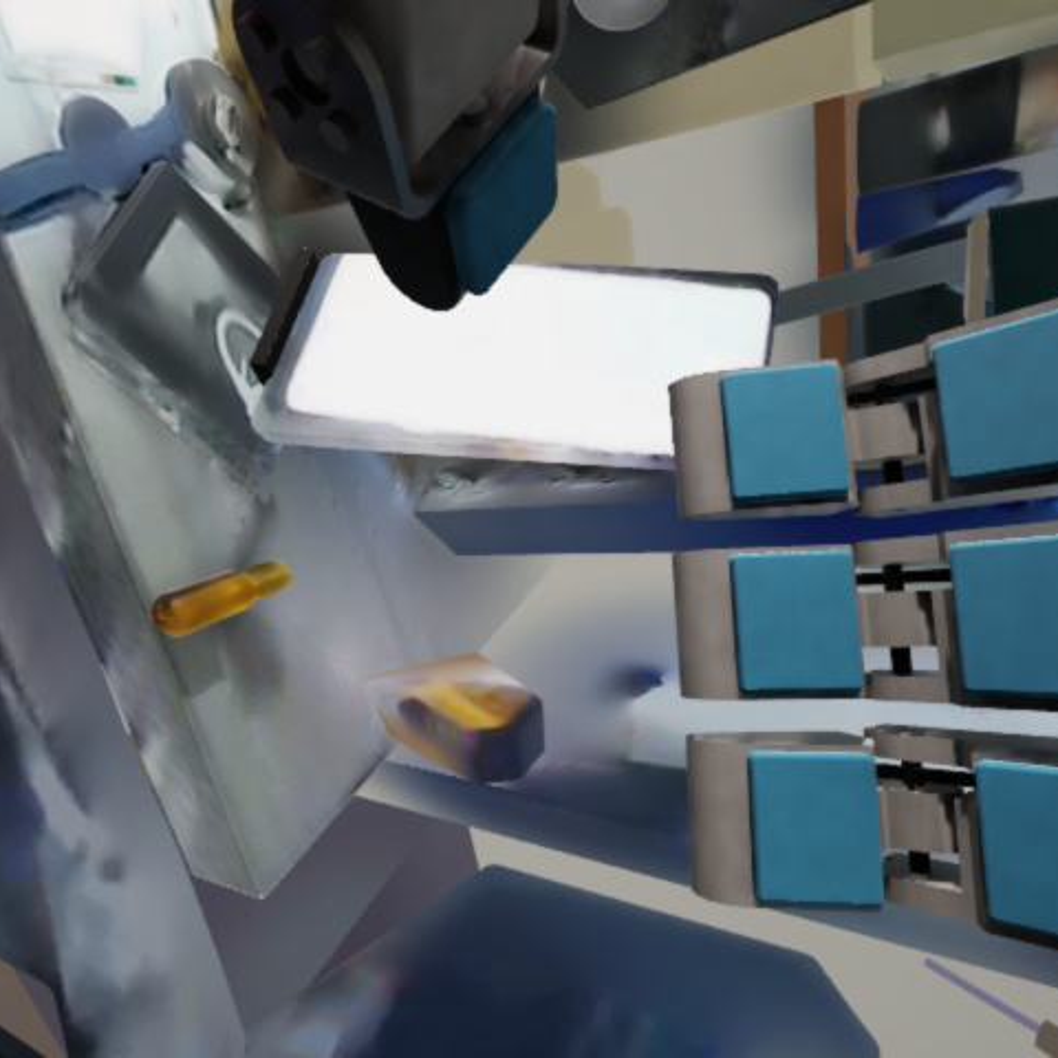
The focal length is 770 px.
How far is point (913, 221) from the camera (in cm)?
55.3
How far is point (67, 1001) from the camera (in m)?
0.461
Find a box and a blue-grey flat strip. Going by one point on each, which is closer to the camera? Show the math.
Box: pixel (494, 737), depth: about 32.0 cm
Blue-grey flat strip: pixel (93, 153), depth: about 25.1 cm
Compare the depths: 25.1 < 32.0
Closer: blue-grey flat strip
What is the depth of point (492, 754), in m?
0.329
